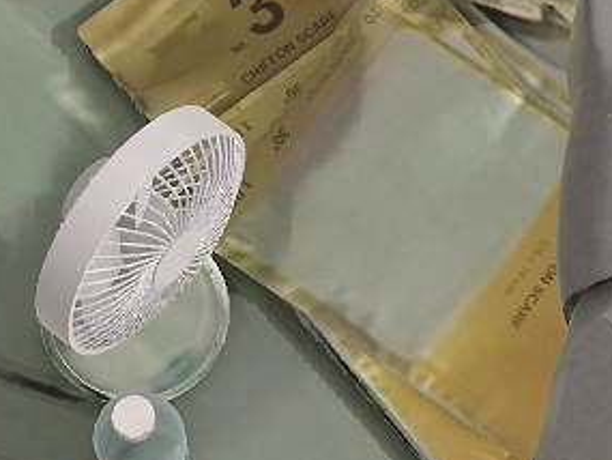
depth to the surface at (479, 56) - 1.80 meters
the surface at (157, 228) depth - 1.46 meters
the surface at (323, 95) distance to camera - 1.78 meters
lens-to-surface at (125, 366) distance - 1.72 meters
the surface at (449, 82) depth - 1.78 meters
